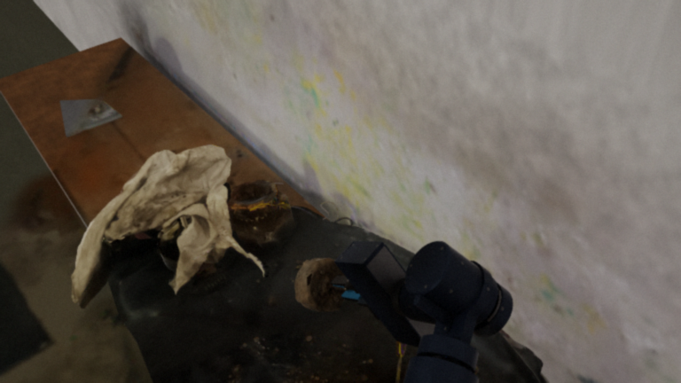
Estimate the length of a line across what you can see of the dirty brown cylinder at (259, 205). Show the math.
True span ~ 13.3 cm
Edge pixels: (241, 184), (287, 239)
Span in pixels = sqrt((287 - 241)**2 + (239 - 184)**2) = 72 px
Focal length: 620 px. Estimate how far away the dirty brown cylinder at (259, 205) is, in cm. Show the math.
Depth = focal length * true span / span in pixels = 620 * 13.3 / 72 = 114.5 cm
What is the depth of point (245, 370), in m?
0.95
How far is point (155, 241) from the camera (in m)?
1.18
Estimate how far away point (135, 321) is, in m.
1.04
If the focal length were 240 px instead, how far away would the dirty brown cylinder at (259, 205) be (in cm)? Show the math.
Depth = focal length * true span / span in pixels = 240 * 13.3 / 72 = 44.3 cm
